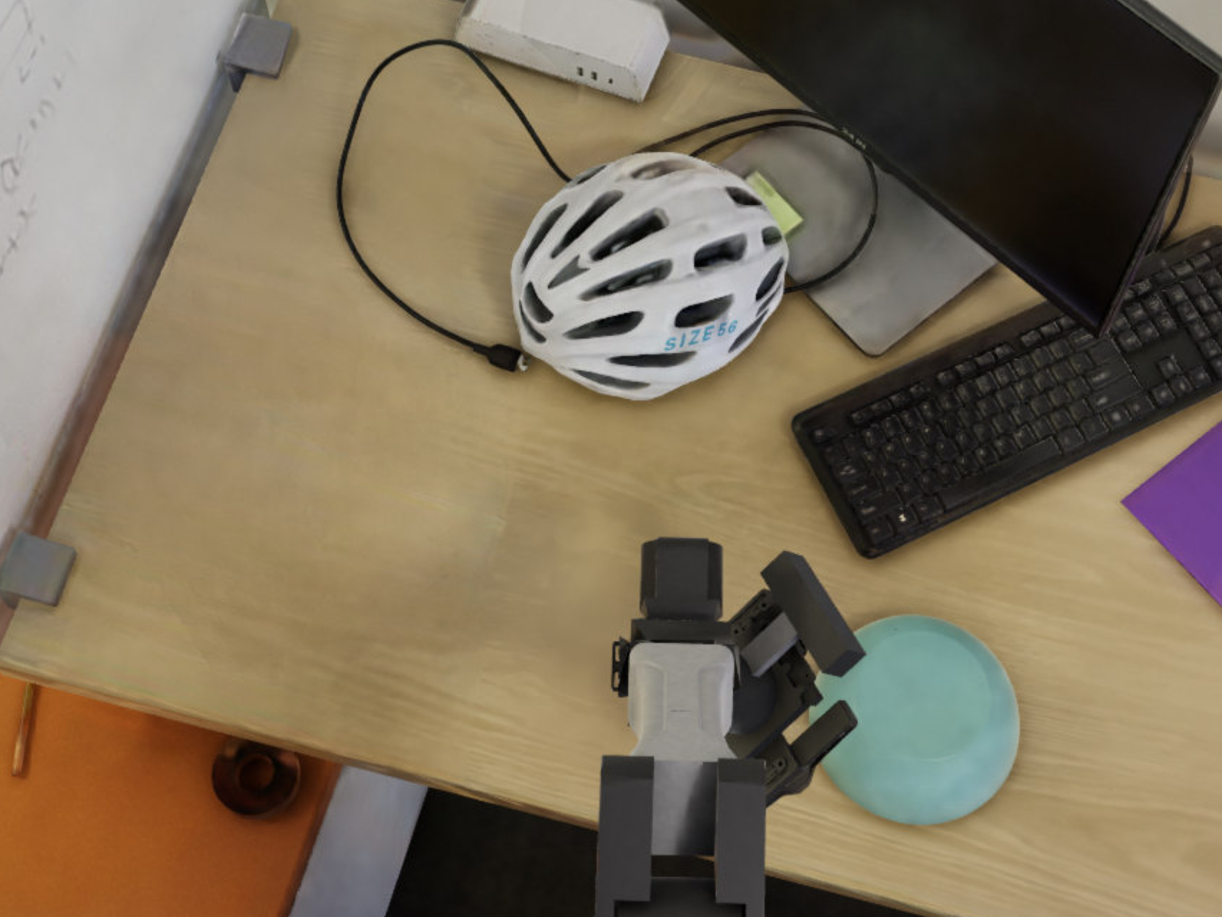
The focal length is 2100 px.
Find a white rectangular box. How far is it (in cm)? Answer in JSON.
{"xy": [617, 43], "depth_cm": 193.9}
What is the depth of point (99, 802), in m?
1.874
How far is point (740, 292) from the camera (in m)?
1.783
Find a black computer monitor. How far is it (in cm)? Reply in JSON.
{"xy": [1009, 86], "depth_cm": 156.0}
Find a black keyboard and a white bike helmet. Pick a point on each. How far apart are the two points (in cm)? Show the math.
Black keyboard: at (947, 434), depth ≈ 179.8 cm
White bike helmet: at (704, 254), depth ≈ 179.5 cm
Offset across the image ≈ 25.9 cm
Depth offset = 179.8 - 179.5 = 0.3 cm
Straight-line distance = sqrt(offset across the image^2 + depth offset^2) = sqrt(25.9^2 + 0.3^2) = 25.9 cm
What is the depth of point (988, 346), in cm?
183.6
